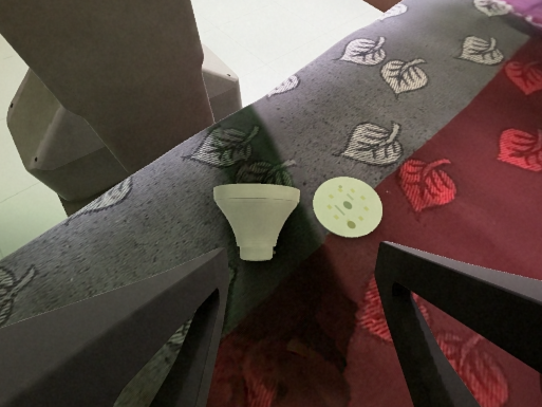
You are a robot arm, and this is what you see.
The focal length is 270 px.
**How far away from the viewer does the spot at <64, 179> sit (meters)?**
I'd say 0.563 m.

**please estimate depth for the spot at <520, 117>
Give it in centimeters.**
The camera is 26.1 cm from the spot at <520, 117>.

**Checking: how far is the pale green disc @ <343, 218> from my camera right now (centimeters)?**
Roughly 20.5 cm.

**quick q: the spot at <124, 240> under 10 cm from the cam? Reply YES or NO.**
NO

